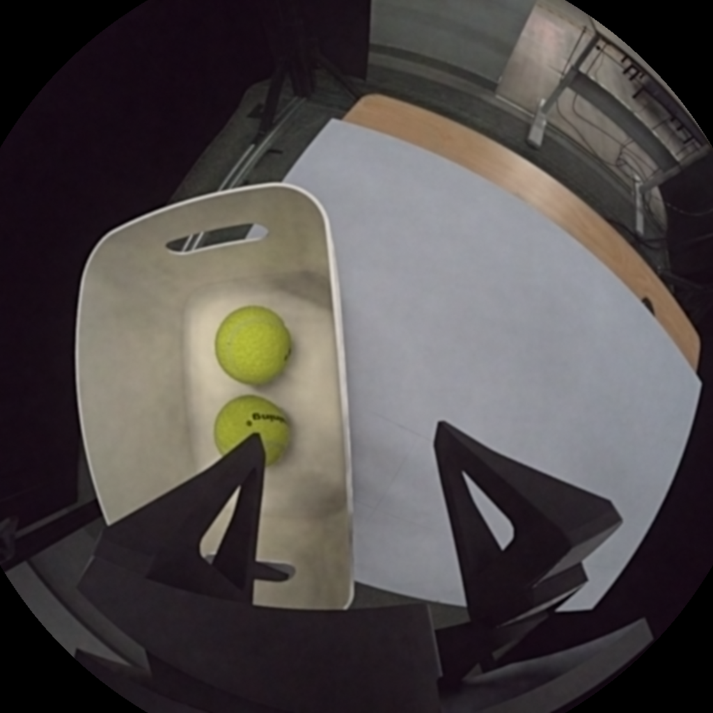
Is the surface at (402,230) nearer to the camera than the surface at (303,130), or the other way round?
It's the surface at (402,230).
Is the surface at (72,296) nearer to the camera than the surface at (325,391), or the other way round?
It's the surface at (325,391).
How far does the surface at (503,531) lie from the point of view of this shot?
Somewhere near 265 mm.
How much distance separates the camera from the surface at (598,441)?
Maybe 263 mm.
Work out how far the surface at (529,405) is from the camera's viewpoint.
That's 266 mm.
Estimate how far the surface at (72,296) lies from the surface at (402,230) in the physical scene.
Roughly 1153 mm.
